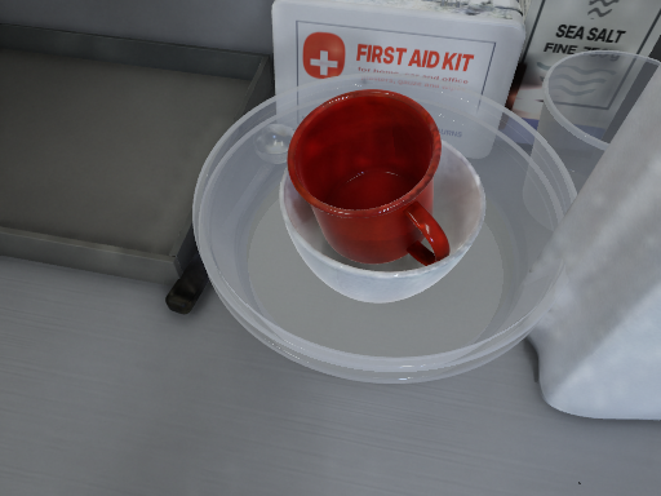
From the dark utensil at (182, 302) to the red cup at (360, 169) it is 164 millimetres.
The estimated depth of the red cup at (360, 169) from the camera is 383 millimetres.
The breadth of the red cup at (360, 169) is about 79 millimetres.
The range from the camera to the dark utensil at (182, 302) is 374 millimetres.
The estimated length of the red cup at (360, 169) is 112 millimetres.
